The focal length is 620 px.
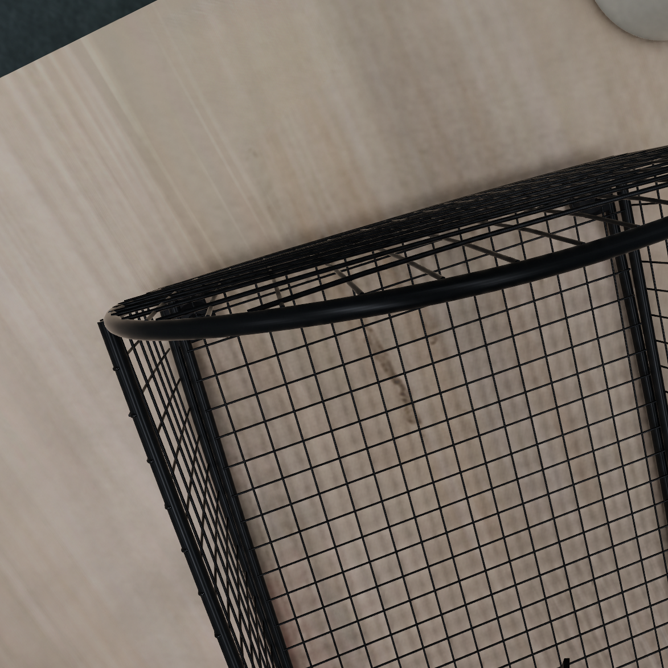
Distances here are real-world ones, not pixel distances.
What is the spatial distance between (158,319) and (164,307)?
1.3 cm

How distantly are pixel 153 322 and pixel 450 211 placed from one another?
0.104 m

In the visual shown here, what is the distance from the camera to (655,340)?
0.922 feet

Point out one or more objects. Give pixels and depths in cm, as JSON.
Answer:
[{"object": "black wire basket", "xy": [587, 199], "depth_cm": 12.4}]

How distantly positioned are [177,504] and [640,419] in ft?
0.731

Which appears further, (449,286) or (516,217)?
(516,217)

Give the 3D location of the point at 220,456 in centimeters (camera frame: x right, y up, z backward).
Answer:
(-4.7, -5.1, -25.8)

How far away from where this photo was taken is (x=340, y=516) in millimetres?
270

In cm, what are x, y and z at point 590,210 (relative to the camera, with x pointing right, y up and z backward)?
(11.1, 5.4, -26.9)

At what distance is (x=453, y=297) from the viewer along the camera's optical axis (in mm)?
97

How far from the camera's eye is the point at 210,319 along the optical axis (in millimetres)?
105

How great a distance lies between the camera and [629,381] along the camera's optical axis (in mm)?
284

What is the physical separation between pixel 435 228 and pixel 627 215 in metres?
0.163

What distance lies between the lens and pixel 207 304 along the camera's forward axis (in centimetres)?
11.5

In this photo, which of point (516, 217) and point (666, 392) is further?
point (666, 392)

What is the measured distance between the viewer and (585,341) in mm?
276

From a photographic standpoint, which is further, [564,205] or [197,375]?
[197,375]

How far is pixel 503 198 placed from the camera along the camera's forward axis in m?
0.186
